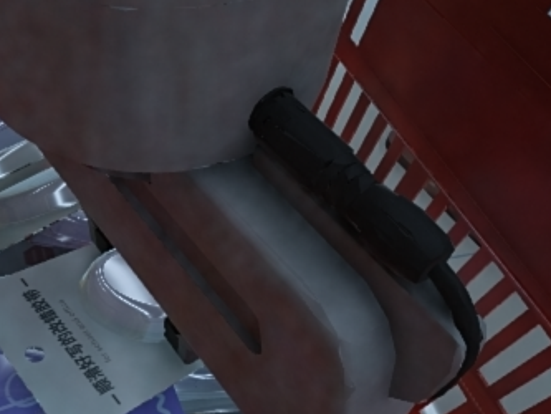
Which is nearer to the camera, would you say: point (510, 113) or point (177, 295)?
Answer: point (177, 295)
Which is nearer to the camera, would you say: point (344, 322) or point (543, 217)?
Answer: point (344, 322)
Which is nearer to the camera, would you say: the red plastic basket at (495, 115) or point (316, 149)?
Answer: point (316, 149)
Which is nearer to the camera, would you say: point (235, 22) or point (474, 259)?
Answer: point (235, 22)
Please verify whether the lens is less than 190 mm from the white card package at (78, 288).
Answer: no
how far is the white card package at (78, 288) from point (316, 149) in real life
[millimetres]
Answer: 153
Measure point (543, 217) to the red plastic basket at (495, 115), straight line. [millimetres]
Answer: 40
